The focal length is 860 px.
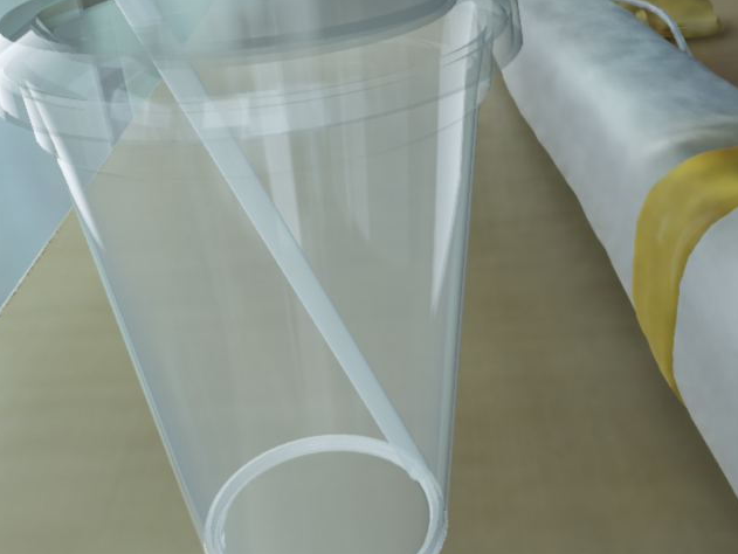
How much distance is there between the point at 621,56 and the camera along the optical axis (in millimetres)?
318

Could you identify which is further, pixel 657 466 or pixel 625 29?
pixel 625 29

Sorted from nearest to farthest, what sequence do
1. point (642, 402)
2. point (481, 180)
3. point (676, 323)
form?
point (676, 323) < point (642, 402) < point (481, 180)

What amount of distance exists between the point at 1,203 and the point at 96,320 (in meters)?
0.384

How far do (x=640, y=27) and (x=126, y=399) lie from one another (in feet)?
0.837

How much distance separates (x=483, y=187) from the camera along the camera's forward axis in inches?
15.37

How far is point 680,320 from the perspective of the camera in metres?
0.200

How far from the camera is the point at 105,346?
0.977 ft

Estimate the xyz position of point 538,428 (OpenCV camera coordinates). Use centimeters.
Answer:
(4.8, 4.3, 24.3)

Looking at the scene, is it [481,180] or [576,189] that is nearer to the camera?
[576,189]

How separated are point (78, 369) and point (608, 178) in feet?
0.601

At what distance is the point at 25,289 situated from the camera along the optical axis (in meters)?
0.339

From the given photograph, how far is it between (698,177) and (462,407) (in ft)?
0.307

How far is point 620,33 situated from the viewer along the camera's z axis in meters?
0.348

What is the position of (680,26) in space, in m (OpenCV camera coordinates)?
(0.209, -0.168, 0.574)

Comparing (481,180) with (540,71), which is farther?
(481,180)

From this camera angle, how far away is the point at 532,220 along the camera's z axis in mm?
358

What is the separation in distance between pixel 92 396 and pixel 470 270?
5.62 inches

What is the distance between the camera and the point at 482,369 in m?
0.269

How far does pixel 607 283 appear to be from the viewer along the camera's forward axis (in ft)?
1.013

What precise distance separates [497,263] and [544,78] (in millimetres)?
84

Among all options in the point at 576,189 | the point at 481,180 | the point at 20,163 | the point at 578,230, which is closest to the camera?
the point at 576,189

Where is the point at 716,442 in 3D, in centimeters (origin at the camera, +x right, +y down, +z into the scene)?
(7.4, 3.5, 18.3)
